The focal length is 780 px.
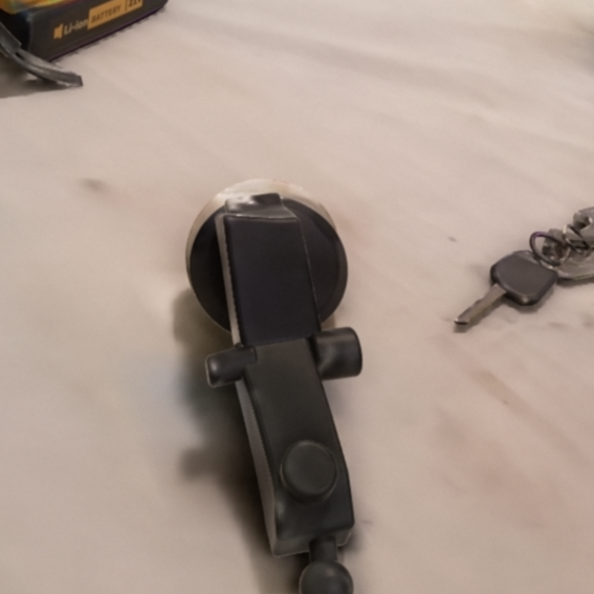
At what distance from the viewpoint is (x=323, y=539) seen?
24.3 cm

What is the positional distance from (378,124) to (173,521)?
255 mm

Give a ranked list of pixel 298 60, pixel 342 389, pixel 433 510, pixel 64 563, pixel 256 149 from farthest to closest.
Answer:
pixel 298 60 > pixel 256 149 > pixel 342 389 > pixel 433 510 > pixel 64 563

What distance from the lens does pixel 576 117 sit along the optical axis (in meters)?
0.447

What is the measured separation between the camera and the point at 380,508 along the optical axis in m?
0.268

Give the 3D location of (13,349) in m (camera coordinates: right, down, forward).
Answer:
(-0.111, 0.021, 0.305)

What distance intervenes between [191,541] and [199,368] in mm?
72

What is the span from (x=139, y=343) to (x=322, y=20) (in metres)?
0.290

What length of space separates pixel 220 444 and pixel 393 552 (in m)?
0.071

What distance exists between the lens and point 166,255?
34.7cm

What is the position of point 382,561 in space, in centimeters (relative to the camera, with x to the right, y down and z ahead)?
(2.8, 8.7, 25.5)

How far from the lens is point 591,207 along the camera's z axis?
1.243 feet

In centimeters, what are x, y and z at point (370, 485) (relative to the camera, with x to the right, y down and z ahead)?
(2.6, 6.6, 27.4)

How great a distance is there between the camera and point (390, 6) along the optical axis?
1.728 ft

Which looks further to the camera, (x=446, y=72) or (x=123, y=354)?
(x=446, y=72)

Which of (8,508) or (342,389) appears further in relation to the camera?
(342,389)

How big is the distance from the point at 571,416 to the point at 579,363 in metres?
0.029

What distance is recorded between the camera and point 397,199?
0.385m

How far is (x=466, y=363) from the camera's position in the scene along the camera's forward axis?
31.6 centimetres

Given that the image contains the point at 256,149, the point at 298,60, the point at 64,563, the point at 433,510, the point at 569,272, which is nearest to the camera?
the point at 64,563

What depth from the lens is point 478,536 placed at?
263 mm

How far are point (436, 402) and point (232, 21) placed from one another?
0.308 m

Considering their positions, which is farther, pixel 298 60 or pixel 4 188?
pixel 298 60
